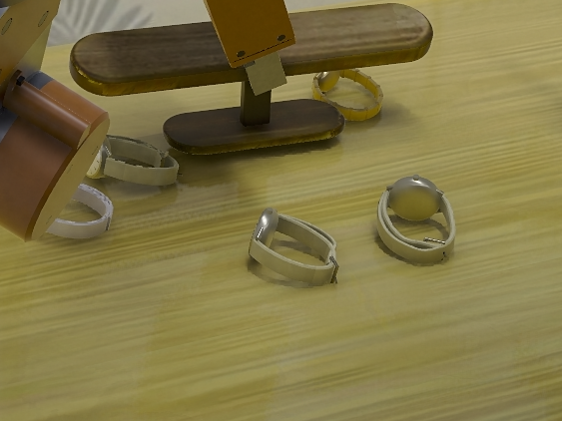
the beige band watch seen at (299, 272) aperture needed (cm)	5.6
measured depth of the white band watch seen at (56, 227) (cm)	102.7
